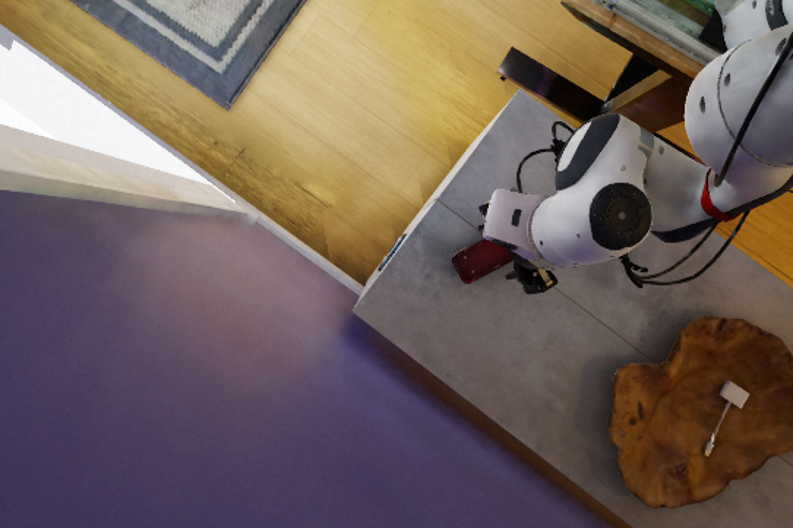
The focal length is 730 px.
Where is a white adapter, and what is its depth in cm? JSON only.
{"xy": [730, 391], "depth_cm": 110.7}
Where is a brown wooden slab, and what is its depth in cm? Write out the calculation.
Position in the image: (670, 395)
Edge pixels: (617, 460), (792, 356)
Apparent size = sqrt((792 - 617)**2 + (460 - 356)**2) = 204 px
Actual size ~ 30.1 cm
Depth = focal length * actual size / apparent size = 730 * 30.1 / 204 = 107.7 cm
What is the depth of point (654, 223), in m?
0.836
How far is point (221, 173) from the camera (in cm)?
193.1
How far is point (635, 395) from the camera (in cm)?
110.2
